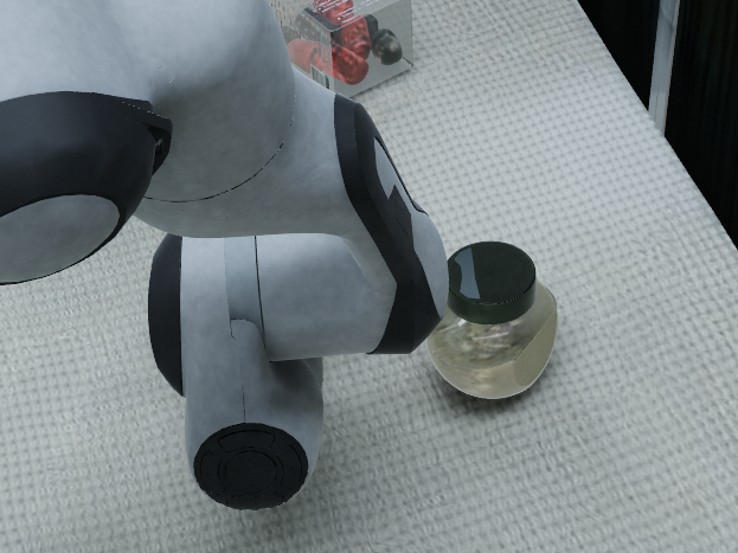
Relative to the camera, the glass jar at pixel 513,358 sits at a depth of 128 cm.
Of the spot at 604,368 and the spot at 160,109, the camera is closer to the spot at 160,109.
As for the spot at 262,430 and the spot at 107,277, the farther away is the spot at 107,277.
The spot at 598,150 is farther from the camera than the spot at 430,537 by 27 cm.
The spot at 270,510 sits 127 cm from the camera.
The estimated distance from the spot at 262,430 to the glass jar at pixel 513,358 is 24 cm.
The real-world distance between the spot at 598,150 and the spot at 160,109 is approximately 76 cm.
